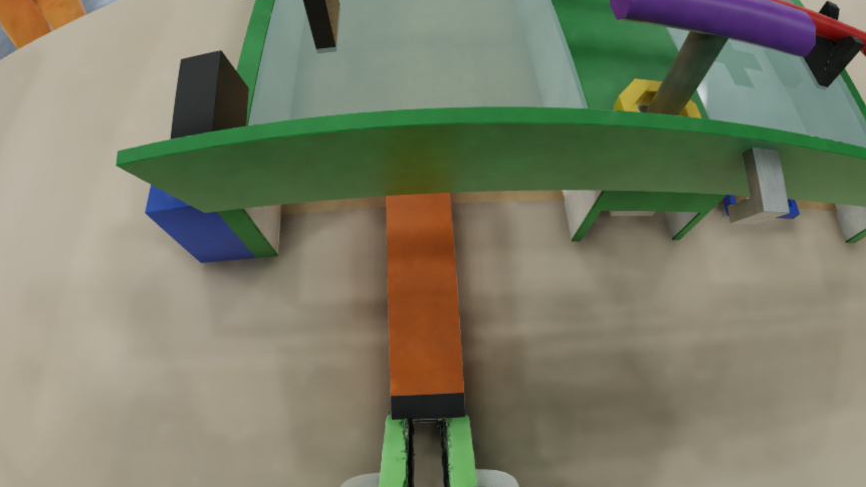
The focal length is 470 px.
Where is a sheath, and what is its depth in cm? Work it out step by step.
Position in the image: (433, 370)
Endpoints: (387, 309), (459, 307)
Apparent size = sqrt((459 - 387)^2 + (309 - 307)^2) = 72 px
Real size ≈ 2.4 cm
Distance from the camera = focal length * real size / apparent size = 470 * 2.4 / 72 = 15.7 cm
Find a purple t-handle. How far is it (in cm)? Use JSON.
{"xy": [791, 29], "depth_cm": 9.0}
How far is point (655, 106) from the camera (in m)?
0.141
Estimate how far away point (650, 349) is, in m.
0.178
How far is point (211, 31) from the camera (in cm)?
24.1
